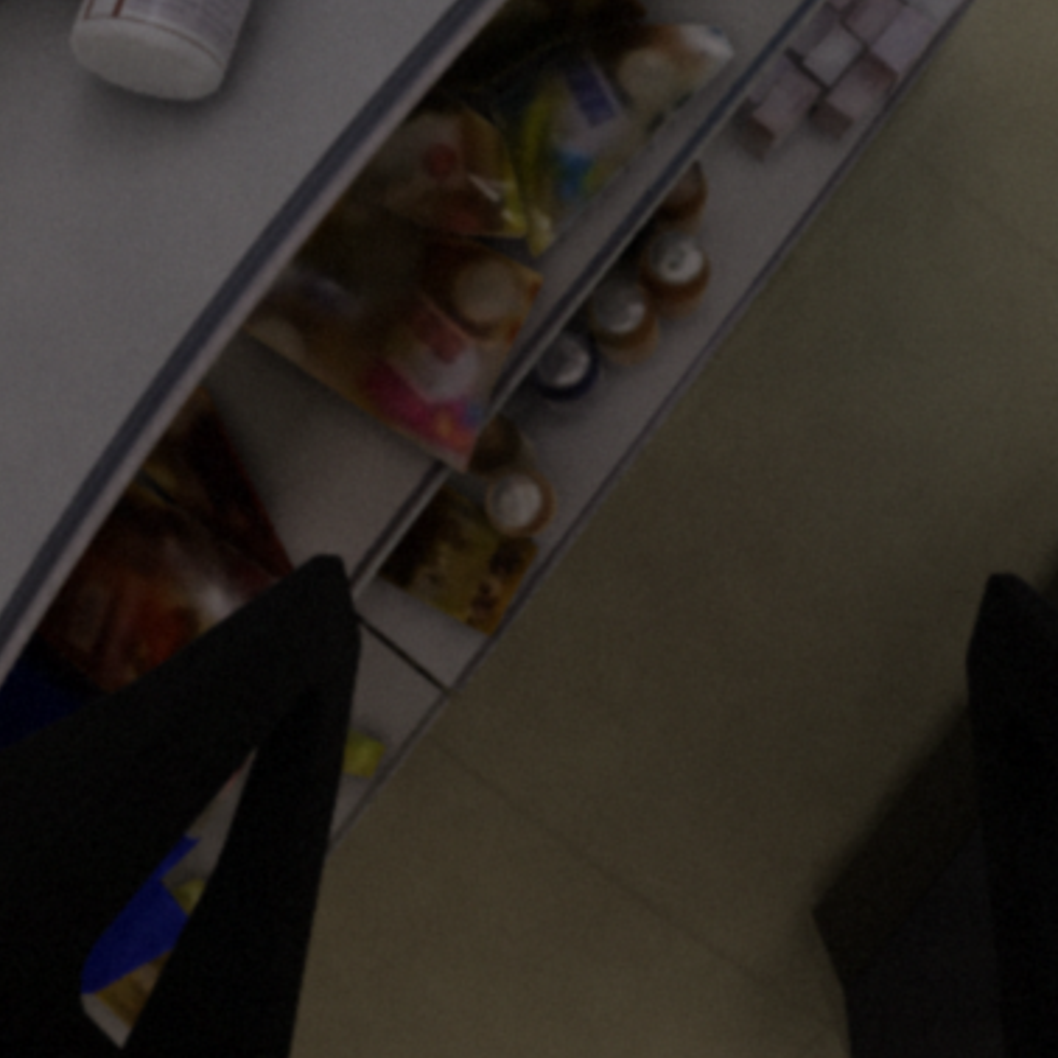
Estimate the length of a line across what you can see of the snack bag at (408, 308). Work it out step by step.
Actual size: about 11.6 cm
Edges: (352, 400), (456, 232)
Apparent size = sqrt((456 - 352)^2 + (400 - 232)^2) = 198 px
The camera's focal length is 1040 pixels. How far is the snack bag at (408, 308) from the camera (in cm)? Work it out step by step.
Depth = focal length * actual size / apparent size = 1040 * 11.6 / 198 = 60.9 cm
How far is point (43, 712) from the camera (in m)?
0.547
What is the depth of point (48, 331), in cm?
27.6
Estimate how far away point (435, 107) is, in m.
0.594
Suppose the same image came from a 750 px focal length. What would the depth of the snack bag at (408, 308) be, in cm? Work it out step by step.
Depth = focal length * actual size / apparent size = 750 * 11.6 / 198 = 43.9 cm
